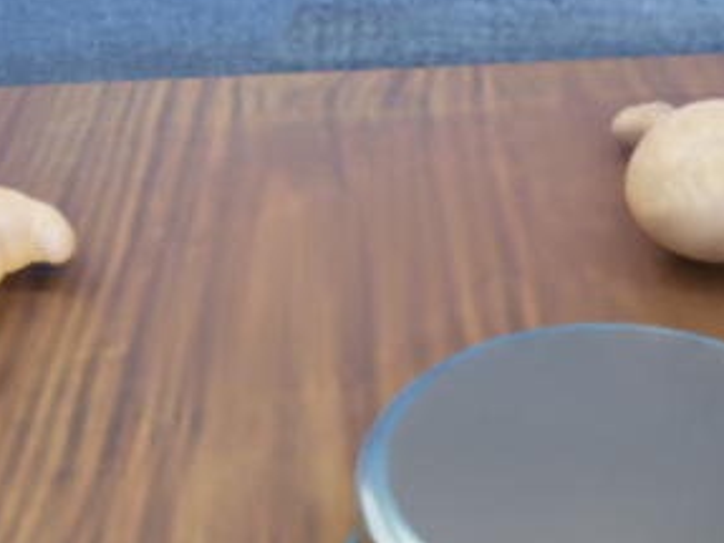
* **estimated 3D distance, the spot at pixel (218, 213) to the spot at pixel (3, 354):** 7.8 cm
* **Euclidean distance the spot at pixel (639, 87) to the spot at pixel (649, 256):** 11.0 cm
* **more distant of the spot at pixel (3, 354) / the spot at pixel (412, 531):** The spot at pixel (3, 354)
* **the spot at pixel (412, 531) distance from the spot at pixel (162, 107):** 25.7 cm
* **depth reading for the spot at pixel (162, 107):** 44.6 cm
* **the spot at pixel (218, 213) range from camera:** 38.3 cm
